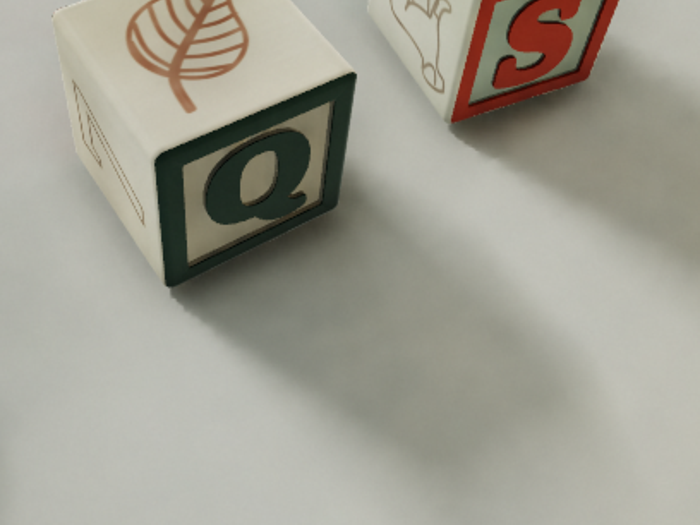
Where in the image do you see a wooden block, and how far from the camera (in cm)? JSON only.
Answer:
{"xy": [215, 131], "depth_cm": 12.0}

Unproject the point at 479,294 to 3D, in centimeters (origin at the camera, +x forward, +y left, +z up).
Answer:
(14.7, -1.9, -0.5)

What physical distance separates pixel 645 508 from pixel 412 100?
76mm

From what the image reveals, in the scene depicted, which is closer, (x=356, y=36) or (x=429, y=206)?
(x=429, y=206)

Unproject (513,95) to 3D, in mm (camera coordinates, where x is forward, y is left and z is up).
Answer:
(166, -28, 28)

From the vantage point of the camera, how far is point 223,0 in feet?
0.44

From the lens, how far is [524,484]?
131 millimetres

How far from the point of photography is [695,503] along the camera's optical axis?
0.432 feet

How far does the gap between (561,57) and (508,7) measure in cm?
2.0

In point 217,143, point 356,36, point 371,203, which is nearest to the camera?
point 217,143

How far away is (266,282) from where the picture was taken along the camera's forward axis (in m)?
0.14

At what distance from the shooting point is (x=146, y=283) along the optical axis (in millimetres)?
142

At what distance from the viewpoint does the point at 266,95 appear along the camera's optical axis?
0.406ft

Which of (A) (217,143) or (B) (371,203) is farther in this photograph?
(B) (371,203)

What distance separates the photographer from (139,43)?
12.7cm

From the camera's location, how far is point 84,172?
153 millimetres

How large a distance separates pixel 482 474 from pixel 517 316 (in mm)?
26

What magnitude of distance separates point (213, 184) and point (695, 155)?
8.7 centimetres
